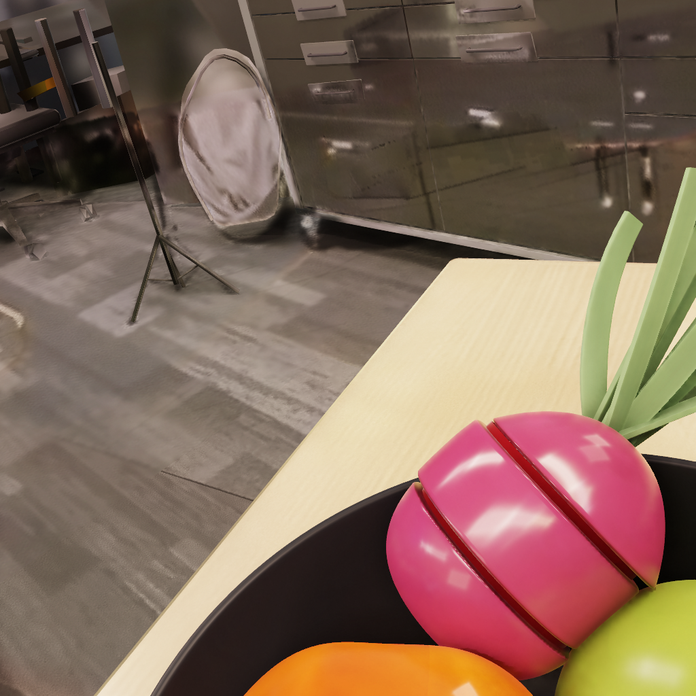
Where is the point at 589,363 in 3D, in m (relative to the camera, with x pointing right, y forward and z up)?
(0.056, 0.199, -0.004)

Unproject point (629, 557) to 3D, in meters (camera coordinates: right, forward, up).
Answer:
(0.056, 0.170, -0.041)

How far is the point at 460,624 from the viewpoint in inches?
6.87

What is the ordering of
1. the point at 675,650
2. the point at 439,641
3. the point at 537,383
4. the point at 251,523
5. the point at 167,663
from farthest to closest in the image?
the point at 537,383 → the point at 251,523 → the point at 167,663 → the point at 439,641 → the point at 675,650

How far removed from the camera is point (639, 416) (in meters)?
0.191

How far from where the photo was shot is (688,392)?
194 millimetres

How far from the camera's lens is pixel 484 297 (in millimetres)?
431

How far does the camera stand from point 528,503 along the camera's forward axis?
0.560ft

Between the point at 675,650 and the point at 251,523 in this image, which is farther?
the point at 251,523

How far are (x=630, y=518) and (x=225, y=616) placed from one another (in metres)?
0.093

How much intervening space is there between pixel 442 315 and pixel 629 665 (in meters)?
0.274

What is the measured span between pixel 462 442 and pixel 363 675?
5.5cm

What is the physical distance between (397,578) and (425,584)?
0.010 meters

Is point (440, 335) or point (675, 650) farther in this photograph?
point (440, 335)

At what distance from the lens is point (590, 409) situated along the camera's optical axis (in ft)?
0.643

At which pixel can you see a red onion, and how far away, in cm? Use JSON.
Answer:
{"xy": [601, 472], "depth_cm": 17.4}

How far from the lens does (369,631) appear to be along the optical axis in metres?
0.225

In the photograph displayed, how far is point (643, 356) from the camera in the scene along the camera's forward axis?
0.620 ft
